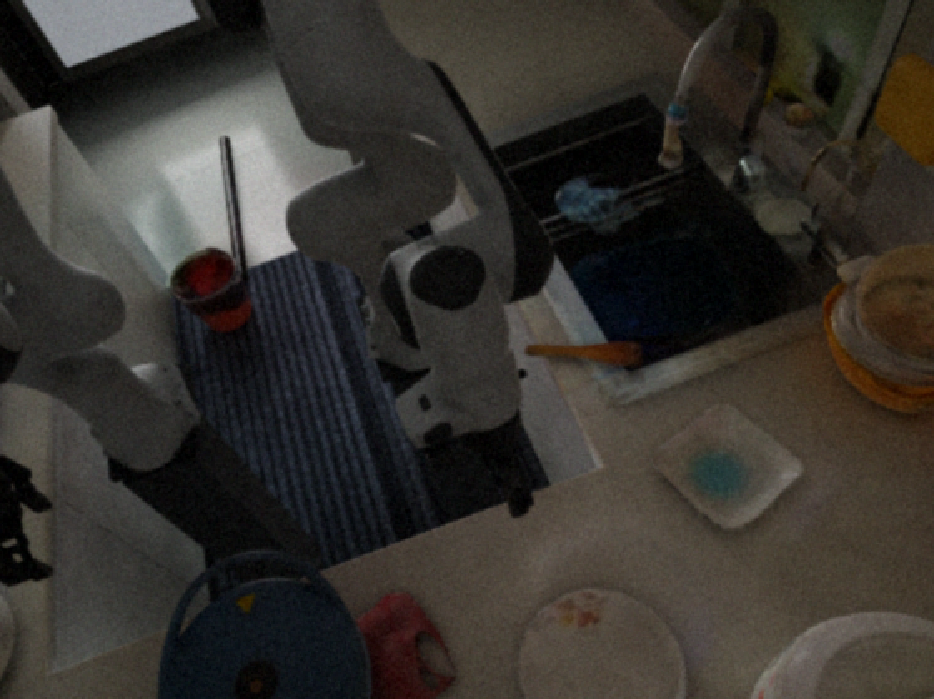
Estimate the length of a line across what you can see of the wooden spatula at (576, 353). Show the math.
Physical size ≈ 19.5 cm
Edges: (524, 353), (640, 353)
Apparent size = 640 − 524 = 116 px
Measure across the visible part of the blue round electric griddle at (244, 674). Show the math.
Physical size ≈ 30.0 cm
Edges: (158, 674), (370, 674)
Apparent size = 370 − 158 = 212 px
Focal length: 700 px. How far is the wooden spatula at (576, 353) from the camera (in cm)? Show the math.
Distance from the camera = focal length × physical size / apparent size = 700 × 19.5 / 116 = 117.7 cm
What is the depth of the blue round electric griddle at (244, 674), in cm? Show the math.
Distance from the camera = focal length × physical size / apparent size = 700 × 30.0 / 212 = 99.1 cm
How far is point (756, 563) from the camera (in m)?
0.98
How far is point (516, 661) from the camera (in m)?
0.97
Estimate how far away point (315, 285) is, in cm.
256.9
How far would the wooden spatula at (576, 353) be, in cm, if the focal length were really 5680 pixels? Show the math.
Distance from the camera = focal length × physical size / apparent size = 5680 × 19.5 / 116 = 954.8 cm
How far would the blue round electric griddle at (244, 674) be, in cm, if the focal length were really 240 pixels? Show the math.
Distance from the camera = focal length × physical size / apparent size = 240 × 30.0 / 212 = 34.0 cm
